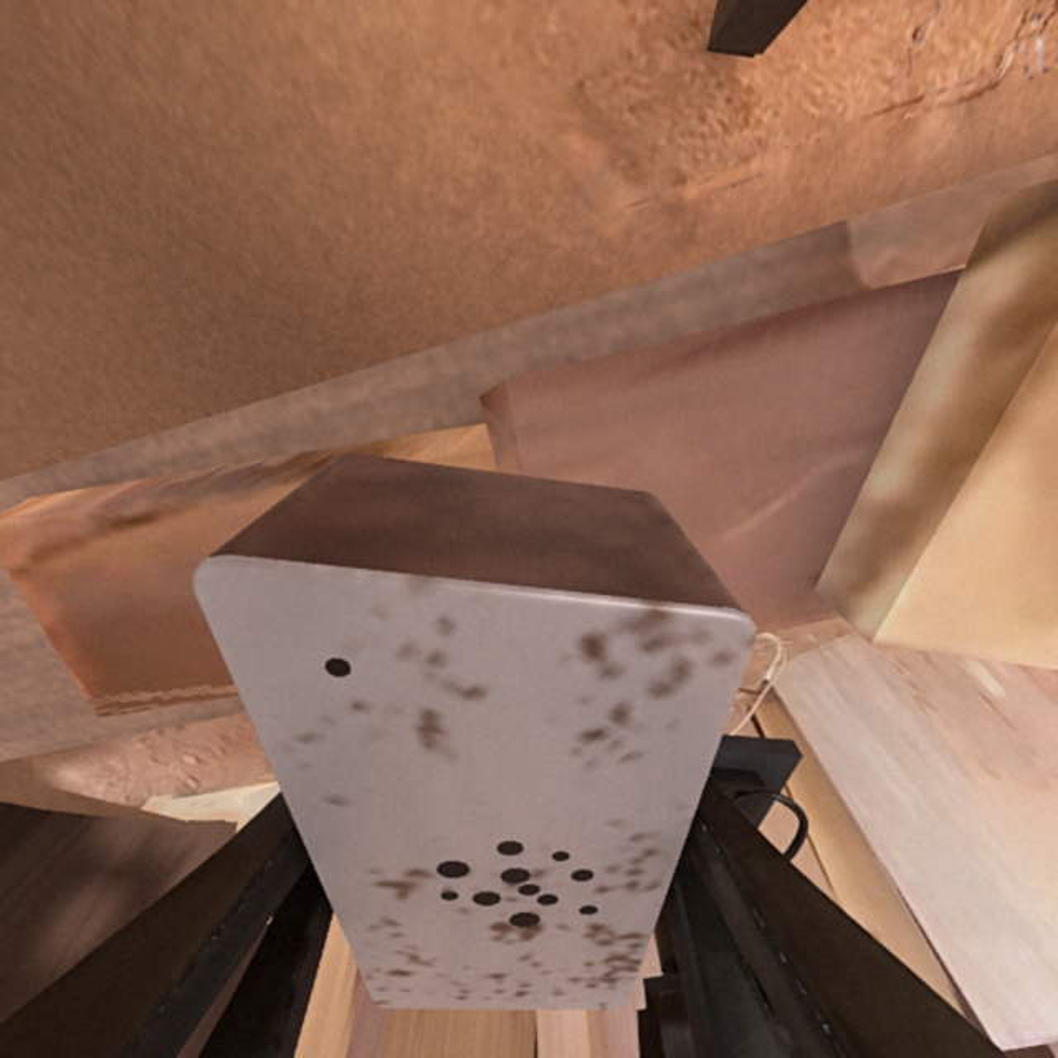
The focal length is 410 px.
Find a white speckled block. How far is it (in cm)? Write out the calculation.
Location: (447, 769)
Edges: (248, 714), (708, 775)
Size in pixels = √((708 - 248)² + (775 - 714)²) = 464 px
Actual size ≈ 6.2 cm
Distance from the camera = focal length · actual size / size in pixels = 410 · 6.2 / 464 = 5.5 cm
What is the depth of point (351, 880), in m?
0.070
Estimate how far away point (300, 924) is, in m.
0.073
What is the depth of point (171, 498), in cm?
18.6
